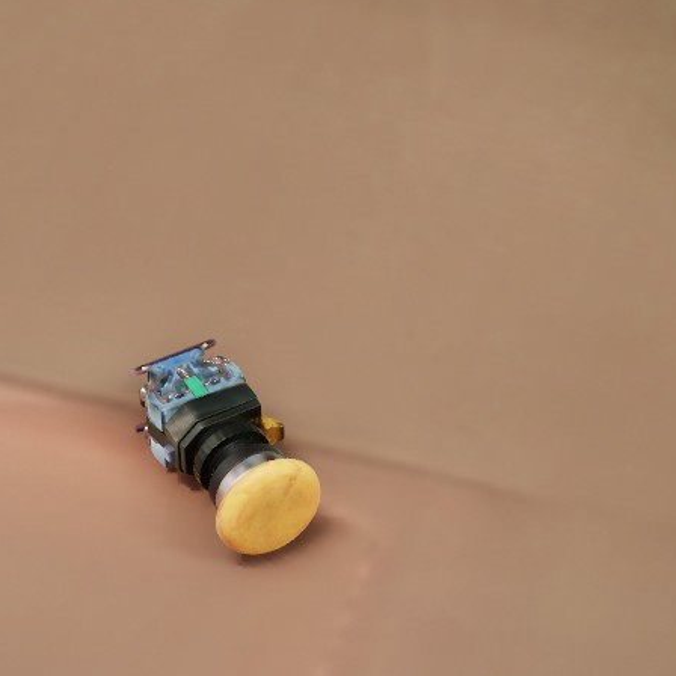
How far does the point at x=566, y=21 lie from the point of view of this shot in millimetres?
1084
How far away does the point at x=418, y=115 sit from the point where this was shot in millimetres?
1039
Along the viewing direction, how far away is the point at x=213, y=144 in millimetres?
1025
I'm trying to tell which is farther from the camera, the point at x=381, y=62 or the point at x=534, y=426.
point at x=381, y=62
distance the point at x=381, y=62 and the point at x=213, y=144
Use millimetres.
86
